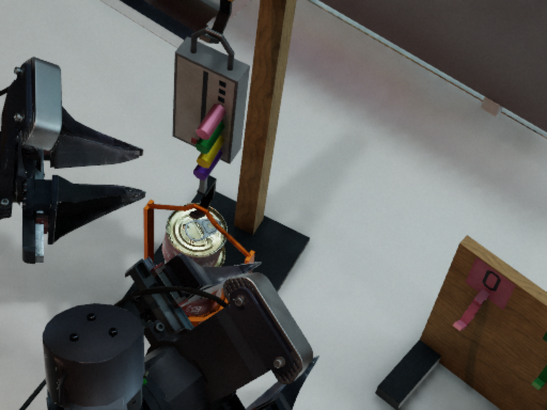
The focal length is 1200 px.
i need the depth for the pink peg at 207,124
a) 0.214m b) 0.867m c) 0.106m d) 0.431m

b) 0.867m

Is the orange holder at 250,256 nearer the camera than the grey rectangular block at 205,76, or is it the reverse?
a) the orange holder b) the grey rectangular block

b) the grey rectangular block

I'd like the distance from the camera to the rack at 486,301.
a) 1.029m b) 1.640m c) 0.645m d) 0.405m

a) 1.029m

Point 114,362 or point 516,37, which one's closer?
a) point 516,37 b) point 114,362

b) point 114,362

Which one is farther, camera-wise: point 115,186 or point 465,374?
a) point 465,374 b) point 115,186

a) point 465,374

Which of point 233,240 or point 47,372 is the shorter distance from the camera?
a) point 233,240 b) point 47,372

b) point 47,372

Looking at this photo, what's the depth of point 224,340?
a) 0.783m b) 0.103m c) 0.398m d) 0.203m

a) 0.783m

